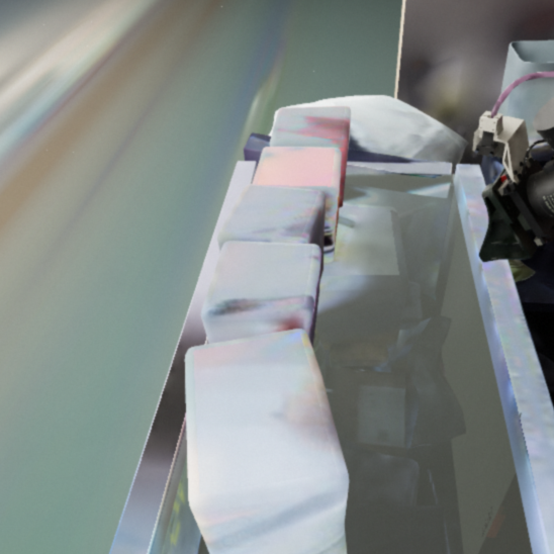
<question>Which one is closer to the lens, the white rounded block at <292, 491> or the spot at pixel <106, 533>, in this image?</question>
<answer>white rounded block at <292, 491></answer>
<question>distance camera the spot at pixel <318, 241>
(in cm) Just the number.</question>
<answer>73.0</answer>
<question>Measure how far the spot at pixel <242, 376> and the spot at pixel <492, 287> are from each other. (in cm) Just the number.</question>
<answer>43.5</answer>
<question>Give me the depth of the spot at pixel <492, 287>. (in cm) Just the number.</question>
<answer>75.9</answer>
